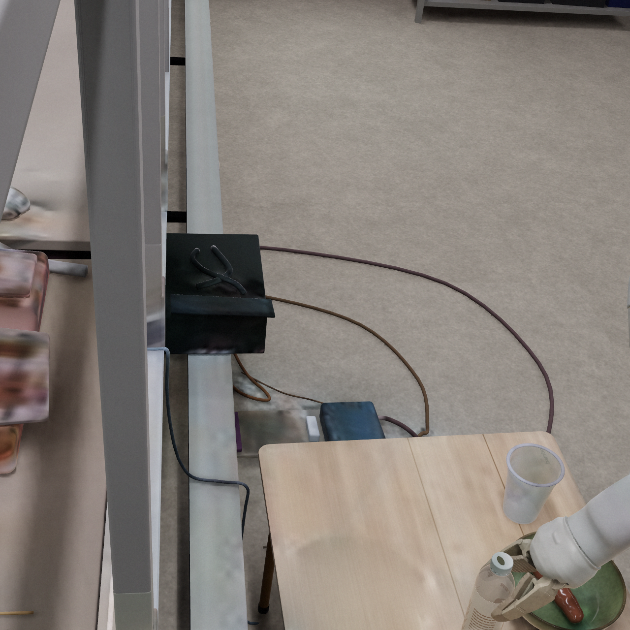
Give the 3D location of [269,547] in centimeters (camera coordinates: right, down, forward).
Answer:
(-9.1, 46.5, 191.1)

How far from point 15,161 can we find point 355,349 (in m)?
2.639

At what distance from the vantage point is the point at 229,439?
1.869 m

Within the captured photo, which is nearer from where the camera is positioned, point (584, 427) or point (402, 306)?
point (584, 427)

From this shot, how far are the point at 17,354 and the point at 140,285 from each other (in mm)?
835

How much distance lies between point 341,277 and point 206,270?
1.039 meters

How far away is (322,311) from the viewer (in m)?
2.912

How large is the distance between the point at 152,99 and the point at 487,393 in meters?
1.701

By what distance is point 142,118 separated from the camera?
1.234 meters

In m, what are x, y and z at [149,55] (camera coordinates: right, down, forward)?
(-0.205, -0.322, 1.183)

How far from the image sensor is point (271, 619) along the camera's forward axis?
205.2 cm

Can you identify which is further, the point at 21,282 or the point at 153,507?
the point at 21,282

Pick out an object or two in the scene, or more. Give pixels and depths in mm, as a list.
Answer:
- translucent plastic cup (539,473): 1743 mm

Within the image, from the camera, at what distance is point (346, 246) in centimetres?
321.4

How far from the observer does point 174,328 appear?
2003 mm

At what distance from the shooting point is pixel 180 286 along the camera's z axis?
204.8cm

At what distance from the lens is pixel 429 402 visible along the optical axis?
8.660 feet
